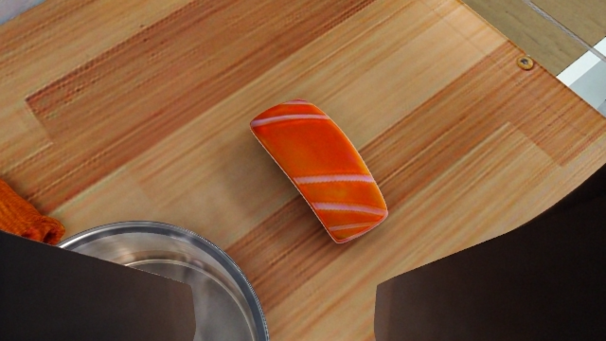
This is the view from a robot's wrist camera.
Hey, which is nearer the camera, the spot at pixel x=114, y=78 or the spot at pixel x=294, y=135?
spot at pixel x=294, y=135
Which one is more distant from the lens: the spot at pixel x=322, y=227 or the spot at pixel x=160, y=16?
spot at pixel x=160, y=16
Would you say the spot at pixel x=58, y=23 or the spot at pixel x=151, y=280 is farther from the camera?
spot at pixel x=58, y=23
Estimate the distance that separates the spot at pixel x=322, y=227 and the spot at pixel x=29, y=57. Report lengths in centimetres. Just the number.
16.9
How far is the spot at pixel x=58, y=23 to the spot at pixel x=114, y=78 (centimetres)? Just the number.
4.9
